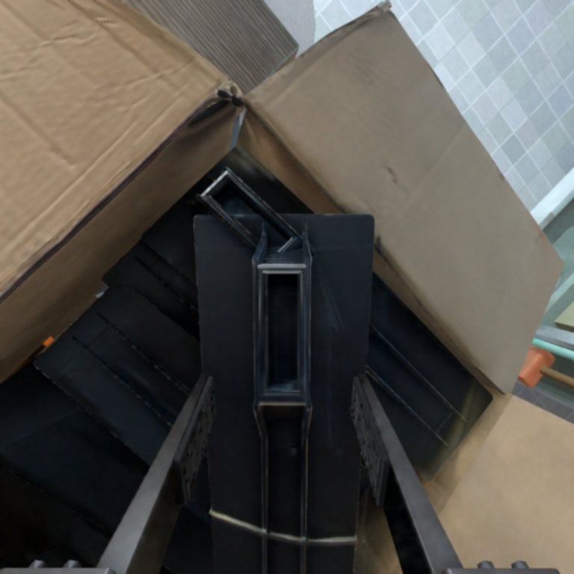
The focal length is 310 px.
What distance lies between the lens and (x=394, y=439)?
4.60 inches

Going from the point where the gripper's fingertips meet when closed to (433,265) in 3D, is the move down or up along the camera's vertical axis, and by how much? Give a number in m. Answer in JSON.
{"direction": "up", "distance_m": 0.072}

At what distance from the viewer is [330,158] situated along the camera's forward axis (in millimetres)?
215

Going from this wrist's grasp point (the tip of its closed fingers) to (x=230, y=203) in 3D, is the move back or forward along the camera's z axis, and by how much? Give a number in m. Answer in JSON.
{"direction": "forward", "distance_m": 0.048}

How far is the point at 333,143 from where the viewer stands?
0.217 meters

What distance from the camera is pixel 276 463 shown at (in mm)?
211

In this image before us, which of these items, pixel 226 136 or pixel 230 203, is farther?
pixel 226 136

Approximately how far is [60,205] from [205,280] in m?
0.093

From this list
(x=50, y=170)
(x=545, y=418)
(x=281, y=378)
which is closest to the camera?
(x=281, y=378)

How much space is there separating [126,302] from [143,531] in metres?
0.204

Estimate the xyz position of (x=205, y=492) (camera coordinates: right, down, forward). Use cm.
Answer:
(-6.9, 17.3, 26.4)

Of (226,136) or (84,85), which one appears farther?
(226,136)

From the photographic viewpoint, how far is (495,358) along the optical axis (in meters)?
0.257

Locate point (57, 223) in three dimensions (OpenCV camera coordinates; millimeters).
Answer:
(-132, -36, 179)

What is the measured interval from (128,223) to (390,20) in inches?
10.56

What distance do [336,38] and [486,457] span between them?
1.084 feet

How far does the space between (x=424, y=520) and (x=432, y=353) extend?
0.190 m

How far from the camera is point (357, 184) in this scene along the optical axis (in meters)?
0.220

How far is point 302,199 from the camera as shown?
0.847 feet

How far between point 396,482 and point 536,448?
0.190 m

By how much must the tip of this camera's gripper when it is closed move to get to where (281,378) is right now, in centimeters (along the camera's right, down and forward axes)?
(-0.1, -0.8, 0.0)

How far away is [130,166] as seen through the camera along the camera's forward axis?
186 mm

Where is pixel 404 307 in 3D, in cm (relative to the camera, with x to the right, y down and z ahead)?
(9.8, 1.7, 26.1)

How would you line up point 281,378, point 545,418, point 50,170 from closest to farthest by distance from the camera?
point 281,378, point 50,170, point 545,418

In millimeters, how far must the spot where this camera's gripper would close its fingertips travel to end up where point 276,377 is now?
9

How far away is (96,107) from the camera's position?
7.59 inches

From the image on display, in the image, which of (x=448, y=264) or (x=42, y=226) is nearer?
(x=42, y=226)
